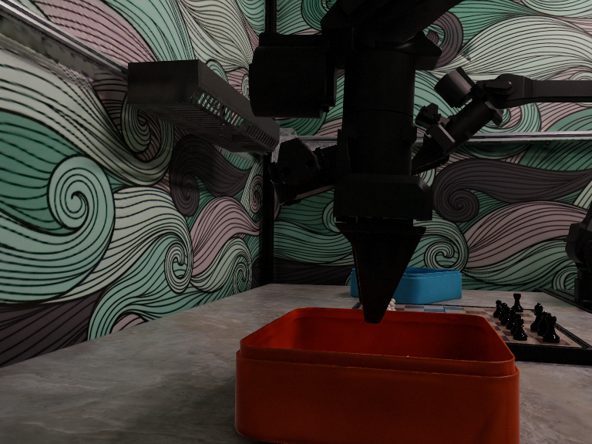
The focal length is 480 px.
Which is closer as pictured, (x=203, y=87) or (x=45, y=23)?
(x=45, y=23)

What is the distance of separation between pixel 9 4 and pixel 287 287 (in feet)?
2.79

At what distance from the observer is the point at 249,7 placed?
50.75 inches

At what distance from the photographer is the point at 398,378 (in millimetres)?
286

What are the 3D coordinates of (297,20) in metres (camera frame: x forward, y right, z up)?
(1.418, 0.006, 0.600)

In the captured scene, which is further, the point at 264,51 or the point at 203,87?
the point at 203,87

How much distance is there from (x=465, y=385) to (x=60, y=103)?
59.5cm

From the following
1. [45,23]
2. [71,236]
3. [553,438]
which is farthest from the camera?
[71,236]

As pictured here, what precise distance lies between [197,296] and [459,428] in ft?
2.60

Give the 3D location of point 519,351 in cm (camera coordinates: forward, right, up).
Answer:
(50.7, 24.1, -14.0)

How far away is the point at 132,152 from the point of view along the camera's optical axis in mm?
792

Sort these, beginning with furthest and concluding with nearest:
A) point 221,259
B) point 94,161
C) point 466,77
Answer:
point 221,259 > point 466,77 > point 94,161

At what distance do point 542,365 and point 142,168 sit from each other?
2.167 feet

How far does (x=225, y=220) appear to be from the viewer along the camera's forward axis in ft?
3.80

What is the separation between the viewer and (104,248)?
2.352 feet

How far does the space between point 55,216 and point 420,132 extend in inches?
38.90

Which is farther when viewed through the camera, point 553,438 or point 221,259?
point 221,259

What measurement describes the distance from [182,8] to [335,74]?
0.68 m

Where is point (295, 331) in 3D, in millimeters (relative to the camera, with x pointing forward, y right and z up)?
(478, 0, -110)

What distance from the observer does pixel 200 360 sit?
1.676 feet

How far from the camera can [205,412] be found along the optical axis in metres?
0.36

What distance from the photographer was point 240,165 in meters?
1.25

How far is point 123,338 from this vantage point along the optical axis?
0.62 metres
